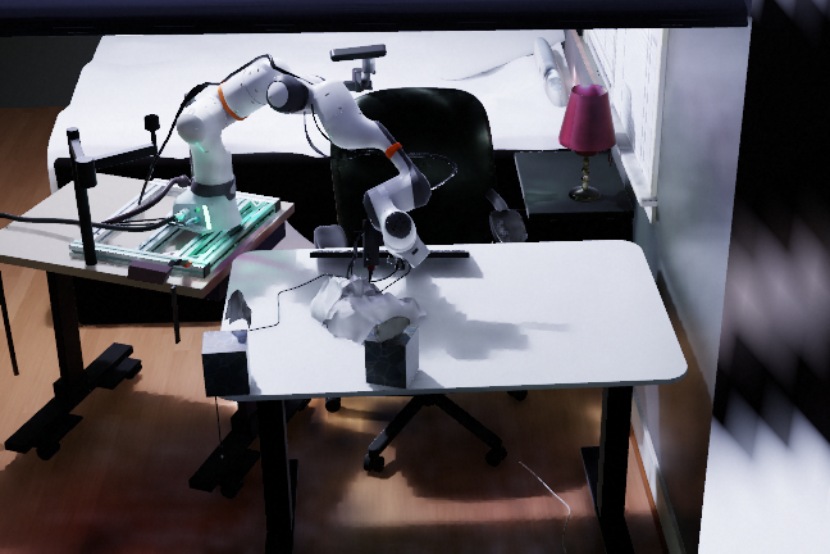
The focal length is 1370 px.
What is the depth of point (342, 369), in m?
3.432
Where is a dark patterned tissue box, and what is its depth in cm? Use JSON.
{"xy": [229, 354], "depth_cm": 326.7}
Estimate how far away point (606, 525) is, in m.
4.020
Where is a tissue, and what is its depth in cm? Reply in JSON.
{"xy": [237, 309], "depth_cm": 336.1}
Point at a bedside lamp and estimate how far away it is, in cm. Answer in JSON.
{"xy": [588, 101], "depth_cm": 434.0}
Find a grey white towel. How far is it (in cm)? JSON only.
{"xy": [349, 310], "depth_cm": 355.9}
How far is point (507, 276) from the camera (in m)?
3.889
